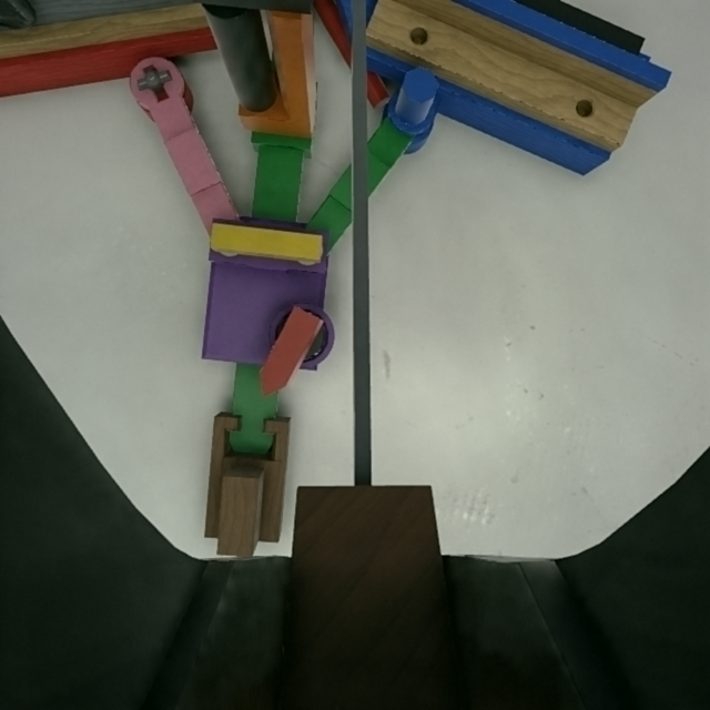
Point [614, 411] sits 359 mm from the camera.
The stepped wooden block @ [500, 67] sits 306 mm from the camera.
The pink link @ [194, 154] sits 315 mm from the camera.
The brown slotted block @ [251, 487] sits 307 mm from the camera.
